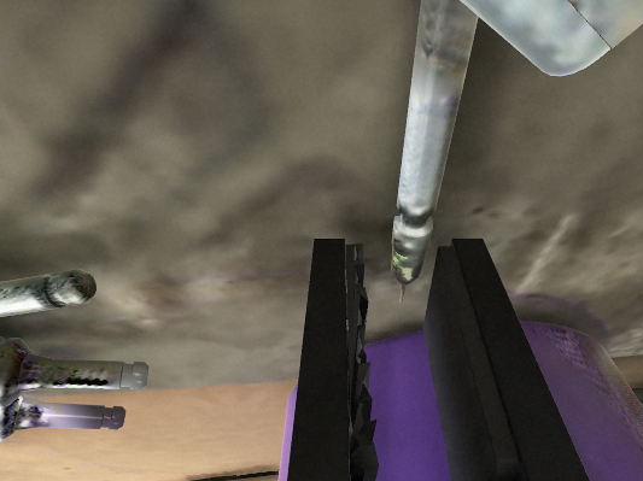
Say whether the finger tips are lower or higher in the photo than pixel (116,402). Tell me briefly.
The finger tips are higher in the photo.
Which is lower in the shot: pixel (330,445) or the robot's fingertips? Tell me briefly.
In the shot, pixel (330,445) appears lower than the robot's fingertips.
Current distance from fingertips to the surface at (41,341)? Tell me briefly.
From the end effector fingertips to the surface at (41,341) it is 4.0 in.
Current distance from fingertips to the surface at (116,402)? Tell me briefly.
From the end effector fingertips to the surface at (116,402) it is 5.1 in.
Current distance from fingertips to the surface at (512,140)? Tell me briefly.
From the end effector fingertips to the surface at (512,140) it is 1.6 in.
